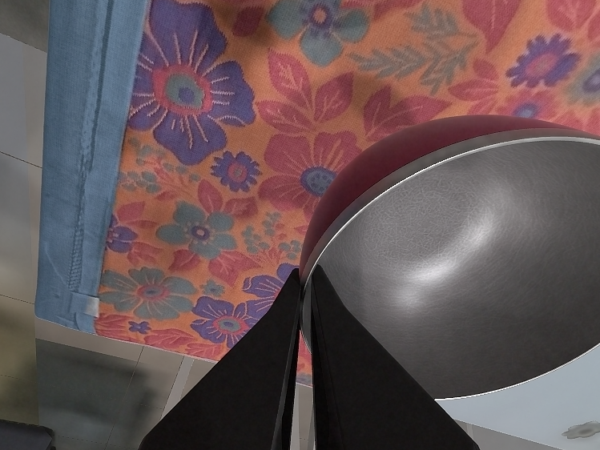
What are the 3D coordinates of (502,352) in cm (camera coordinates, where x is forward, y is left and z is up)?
(13.8, -9.7, -6.1)

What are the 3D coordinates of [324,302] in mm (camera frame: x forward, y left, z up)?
(80, -7, -21)

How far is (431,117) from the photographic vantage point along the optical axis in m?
0.25

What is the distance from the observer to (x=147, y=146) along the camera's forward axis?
0.868ft

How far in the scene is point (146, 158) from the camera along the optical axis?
0.27 meters

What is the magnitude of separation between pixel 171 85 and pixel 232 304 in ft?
0.85

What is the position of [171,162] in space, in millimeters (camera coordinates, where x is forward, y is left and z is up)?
(273, 120, 58)

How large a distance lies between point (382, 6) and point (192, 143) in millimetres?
184

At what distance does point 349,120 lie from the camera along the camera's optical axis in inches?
9.86

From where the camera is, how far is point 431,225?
0.15m

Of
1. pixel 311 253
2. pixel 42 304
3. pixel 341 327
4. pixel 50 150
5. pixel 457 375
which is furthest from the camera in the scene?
pixel 42 304

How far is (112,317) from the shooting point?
1.287 ft

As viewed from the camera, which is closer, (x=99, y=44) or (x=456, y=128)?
(x=456, y=128)

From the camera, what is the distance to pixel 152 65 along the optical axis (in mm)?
228

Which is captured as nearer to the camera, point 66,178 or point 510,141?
point 510,141

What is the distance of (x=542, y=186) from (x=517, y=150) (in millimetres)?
24

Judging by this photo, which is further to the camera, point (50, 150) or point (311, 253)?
point (50, 150)

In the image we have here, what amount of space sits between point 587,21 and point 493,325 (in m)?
0.24

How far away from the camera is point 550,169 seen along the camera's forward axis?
0.11 meters

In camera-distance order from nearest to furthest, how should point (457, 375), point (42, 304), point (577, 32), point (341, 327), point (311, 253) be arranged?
point (341, 327) → point (311, 253) → point (457, 375) → point (577, 32) → point (42, 304)

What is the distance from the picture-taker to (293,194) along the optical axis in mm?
292

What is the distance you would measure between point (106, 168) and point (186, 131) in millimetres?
88

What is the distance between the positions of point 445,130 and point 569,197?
0.237ft
